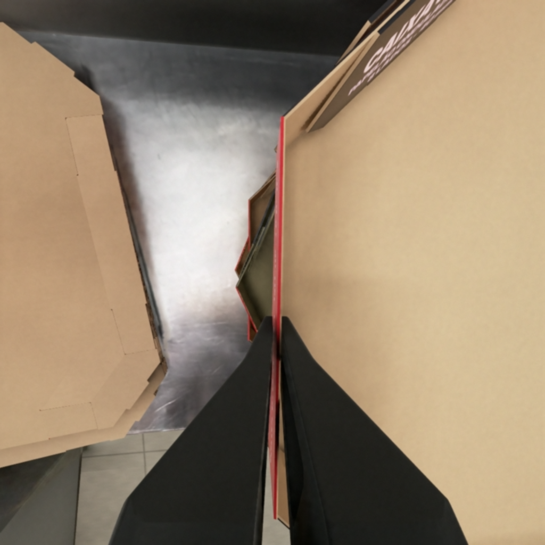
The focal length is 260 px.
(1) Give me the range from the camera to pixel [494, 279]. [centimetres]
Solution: 13.8 cm
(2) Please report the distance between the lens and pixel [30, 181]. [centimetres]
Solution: 26.0 cm
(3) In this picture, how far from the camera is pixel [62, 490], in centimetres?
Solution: 113.1 cm
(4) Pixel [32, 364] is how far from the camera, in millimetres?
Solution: 285 mm
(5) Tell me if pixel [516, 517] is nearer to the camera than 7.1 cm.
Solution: No
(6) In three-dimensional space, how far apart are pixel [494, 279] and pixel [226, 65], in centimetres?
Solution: 34.7 cm
